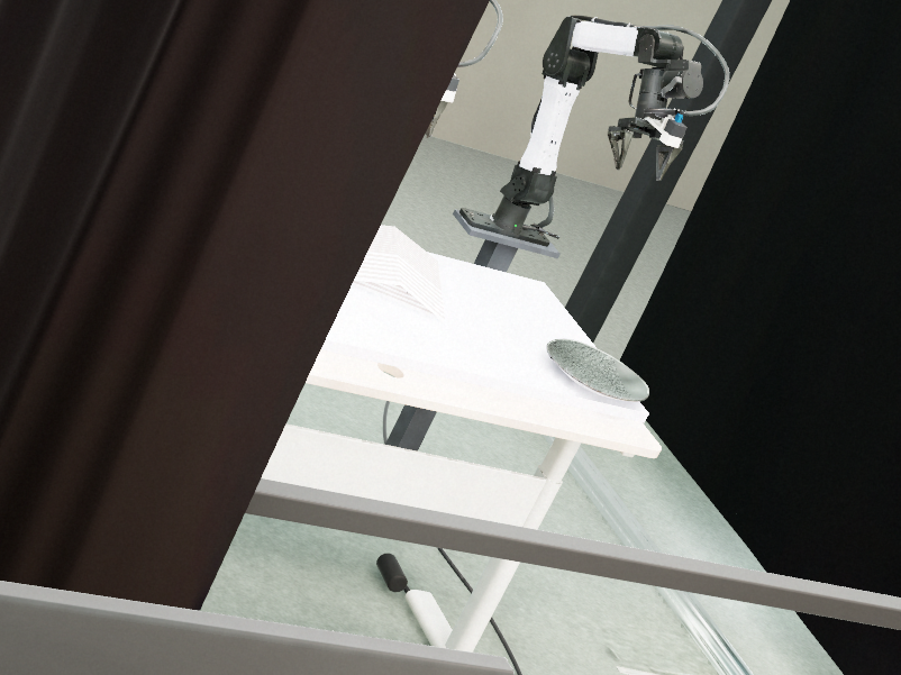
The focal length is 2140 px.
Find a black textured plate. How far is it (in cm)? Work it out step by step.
Location: (591, 372)
Edges: (546, 346), (648, 397)
Span in pixels = √((648 − 546)² + (397 − 346)²) = 114 px
Physical span ≈ 20.8 cm
Distance = focal length × physical span / span in pixels = 2140 × 20.8 / 114 = 390.5 cm
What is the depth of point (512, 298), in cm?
418.8
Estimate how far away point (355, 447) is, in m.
3.880
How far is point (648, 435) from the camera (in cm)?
390.0
